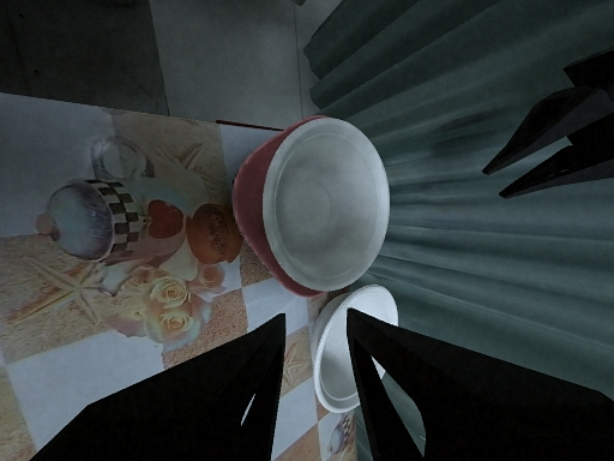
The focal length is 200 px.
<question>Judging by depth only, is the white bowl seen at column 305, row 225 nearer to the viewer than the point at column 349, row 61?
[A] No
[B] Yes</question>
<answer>B</answer>
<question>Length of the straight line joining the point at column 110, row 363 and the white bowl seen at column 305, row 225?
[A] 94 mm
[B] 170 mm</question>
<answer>B</answer>
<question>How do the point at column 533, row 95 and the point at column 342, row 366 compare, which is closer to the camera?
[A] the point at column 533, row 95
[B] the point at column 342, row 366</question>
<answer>B</answer>
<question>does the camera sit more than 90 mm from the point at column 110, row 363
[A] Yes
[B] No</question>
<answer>A</answer>
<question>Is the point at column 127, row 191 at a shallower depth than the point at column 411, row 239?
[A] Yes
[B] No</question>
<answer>A</answer>
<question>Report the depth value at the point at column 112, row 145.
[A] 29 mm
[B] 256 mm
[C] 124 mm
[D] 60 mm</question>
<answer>C</answer>
